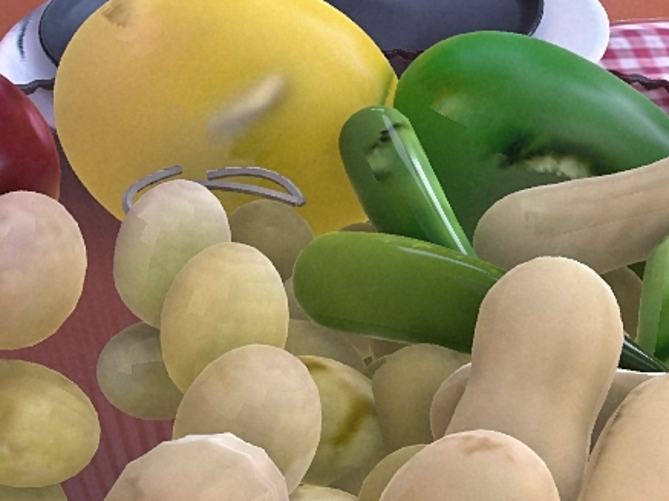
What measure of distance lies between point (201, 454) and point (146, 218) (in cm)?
6.4

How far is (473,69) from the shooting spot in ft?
0.595

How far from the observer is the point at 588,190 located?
0.160m

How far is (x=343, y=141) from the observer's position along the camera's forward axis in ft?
0.585

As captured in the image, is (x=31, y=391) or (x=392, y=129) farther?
(x=392, y=129)

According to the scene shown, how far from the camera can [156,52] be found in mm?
184

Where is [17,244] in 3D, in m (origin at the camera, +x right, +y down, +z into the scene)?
(-0.037, -0.001, 0.135)

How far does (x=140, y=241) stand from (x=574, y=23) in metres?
0.364

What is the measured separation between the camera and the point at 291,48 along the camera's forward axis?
7.21 inches

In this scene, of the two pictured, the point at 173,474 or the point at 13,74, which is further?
the point at 13,74

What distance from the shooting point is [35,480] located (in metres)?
0.149

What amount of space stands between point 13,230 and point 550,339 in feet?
0.211

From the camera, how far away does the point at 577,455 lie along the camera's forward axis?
0.370 feet

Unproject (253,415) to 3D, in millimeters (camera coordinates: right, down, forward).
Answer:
(-9, 18, 122)

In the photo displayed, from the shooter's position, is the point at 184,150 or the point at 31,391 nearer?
the point at 31,391

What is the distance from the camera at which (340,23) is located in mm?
192

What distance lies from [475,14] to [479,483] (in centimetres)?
44.1
